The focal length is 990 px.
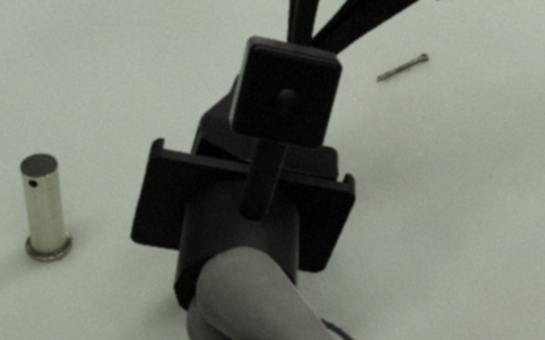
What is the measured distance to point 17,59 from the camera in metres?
0.731

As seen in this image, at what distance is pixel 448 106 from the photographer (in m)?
0.714

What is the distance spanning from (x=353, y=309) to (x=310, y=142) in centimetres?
16.6

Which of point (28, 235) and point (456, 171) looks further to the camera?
point (456, 171)

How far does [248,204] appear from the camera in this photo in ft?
1.516

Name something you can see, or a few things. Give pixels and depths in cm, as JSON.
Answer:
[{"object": "wide silver metal pin", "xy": [37, 245], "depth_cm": 58.9}]

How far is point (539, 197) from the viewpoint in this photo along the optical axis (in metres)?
0.648

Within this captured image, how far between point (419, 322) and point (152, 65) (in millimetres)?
288

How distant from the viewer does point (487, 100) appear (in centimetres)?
72.1

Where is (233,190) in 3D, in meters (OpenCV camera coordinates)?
(-0.018, 0.009, 0.479)

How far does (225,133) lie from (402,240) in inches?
6.70

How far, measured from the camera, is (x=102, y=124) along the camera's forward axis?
0.683 meters

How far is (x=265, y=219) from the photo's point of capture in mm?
470

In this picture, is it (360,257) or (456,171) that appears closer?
(360,257)

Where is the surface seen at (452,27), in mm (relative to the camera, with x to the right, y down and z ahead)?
(146, -115, 790)

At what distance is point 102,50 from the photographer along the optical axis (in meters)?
0.744

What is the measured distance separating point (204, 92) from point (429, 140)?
164 millimetres
